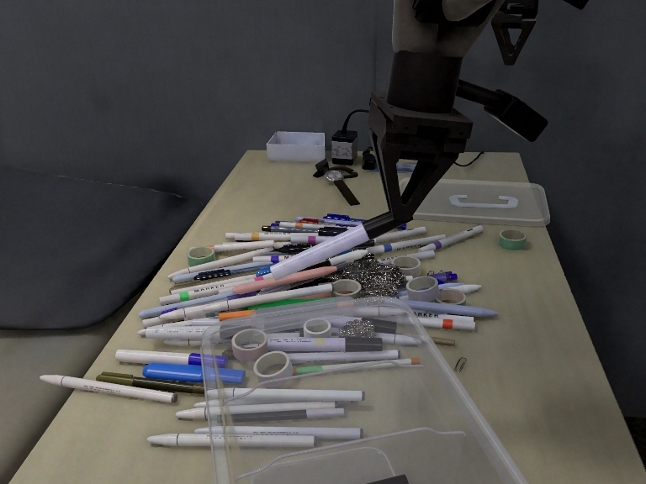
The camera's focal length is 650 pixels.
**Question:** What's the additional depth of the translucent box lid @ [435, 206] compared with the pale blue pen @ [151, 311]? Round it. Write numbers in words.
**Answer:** twelve inches

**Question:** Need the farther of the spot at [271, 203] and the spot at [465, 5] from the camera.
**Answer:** the spot at [271, 203]

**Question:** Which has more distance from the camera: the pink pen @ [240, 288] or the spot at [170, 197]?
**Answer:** the spot at [170, 197]

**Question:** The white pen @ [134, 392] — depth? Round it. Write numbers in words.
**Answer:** twenty-eight inches

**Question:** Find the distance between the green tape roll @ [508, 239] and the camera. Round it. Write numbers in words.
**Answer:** forty-one inches

